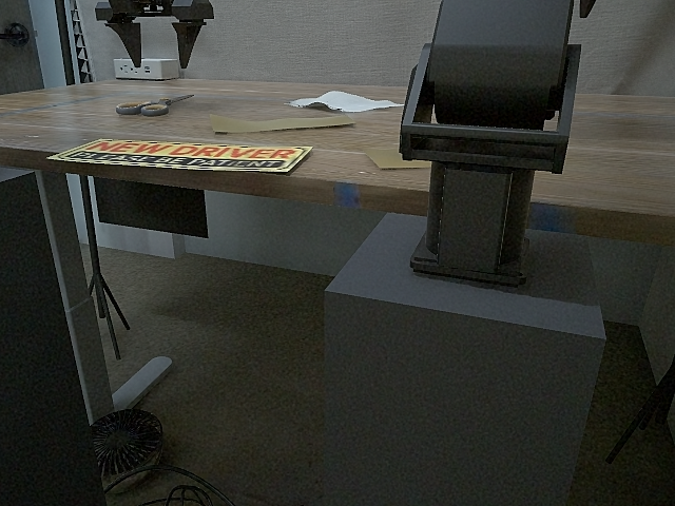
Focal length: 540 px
Can you tell if the yellow new driver sticker at 181,158 is closer to the camera than the small white box at 127,66?

Yes

Is it the case that the point at 210,382 lies farther from the camera than the white tissue at 338,101?

Yes

the gold rectangular sheet at 305,122 vs the point at 288,220, which is further away

point at 288,220

